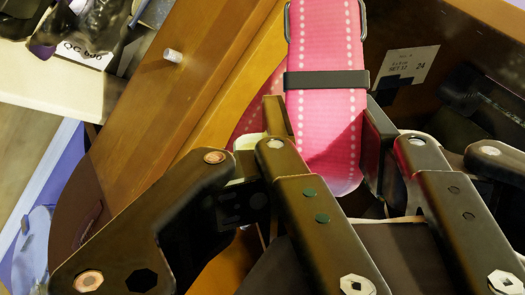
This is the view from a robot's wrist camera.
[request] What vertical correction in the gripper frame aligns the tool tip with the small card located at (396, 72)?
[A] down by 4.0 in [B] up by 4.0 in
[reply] [A]
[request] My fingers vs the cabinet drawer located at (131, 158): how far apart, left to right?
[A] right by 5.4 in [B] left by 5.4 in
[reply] [B]
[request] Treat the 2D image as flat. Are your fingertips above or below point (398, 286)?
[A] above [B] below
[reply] [A]
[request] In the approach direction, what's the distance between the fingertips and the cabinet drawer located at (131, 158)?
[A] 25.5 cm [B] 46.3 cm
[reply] [A]
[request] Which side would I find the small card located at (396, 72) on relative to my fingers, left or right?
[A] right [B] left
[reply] [A]
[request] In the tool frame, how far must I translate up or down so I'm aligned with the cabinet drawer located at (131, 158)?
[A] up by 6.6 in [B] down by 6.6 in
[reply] [B]
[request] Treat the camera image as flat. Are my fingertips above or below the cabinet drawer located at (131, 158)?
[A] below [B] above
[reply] [B]
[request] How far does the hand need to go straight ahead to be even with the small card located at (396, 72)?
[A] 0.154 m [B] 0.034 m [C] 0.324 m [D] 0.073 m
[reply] [C]
